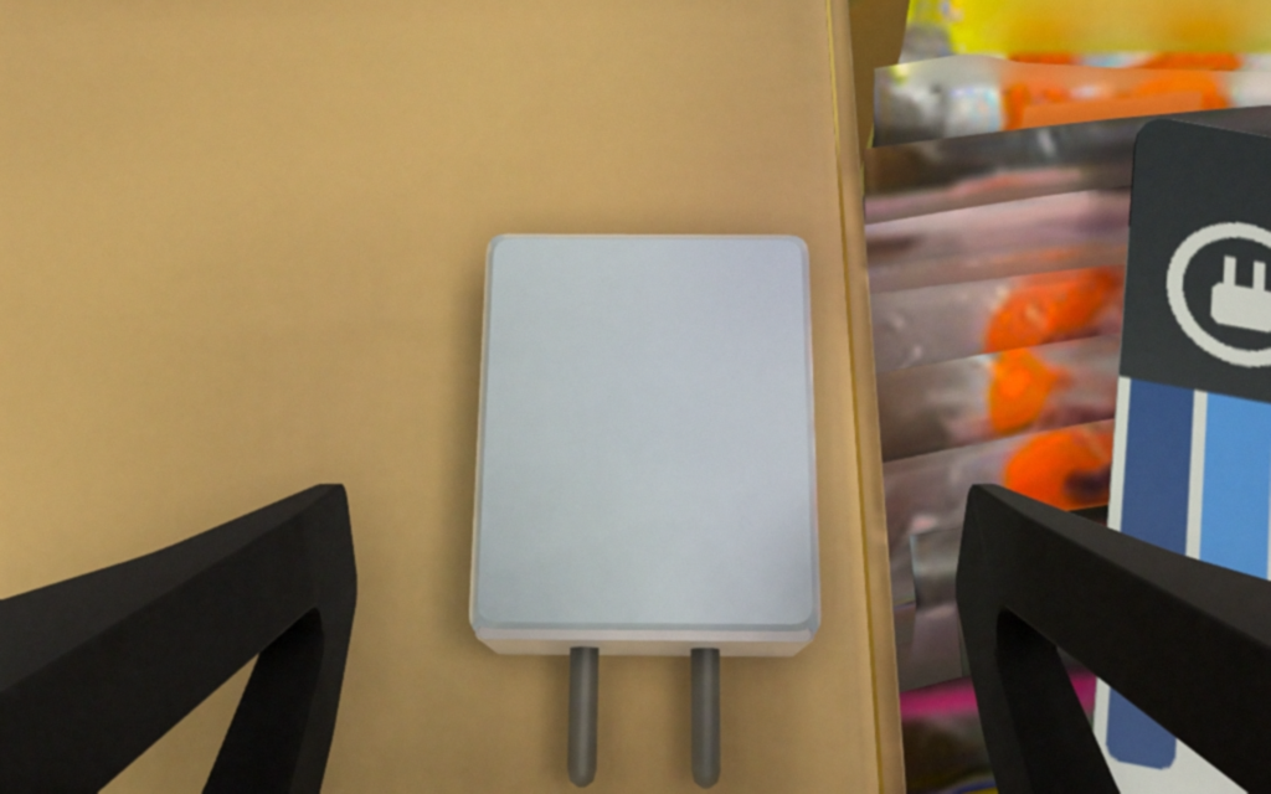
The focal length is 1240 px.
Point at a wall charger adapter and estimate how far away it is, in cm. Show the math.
Pixel: (597, 398)
Edges: (474, 510), (817, 512)
Size in pixels = √((817 - 474)² + (512 - 510)²) = 343 px
Actual size ≈ 4.5 cm
Depth = focal length × actual size / size in pixels = 1240 × 4.5 / 343 = 16.3 cm
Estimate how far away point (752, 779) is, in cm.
17.7
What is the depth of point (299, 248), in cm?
20.2
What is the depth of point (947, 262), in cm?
21.4
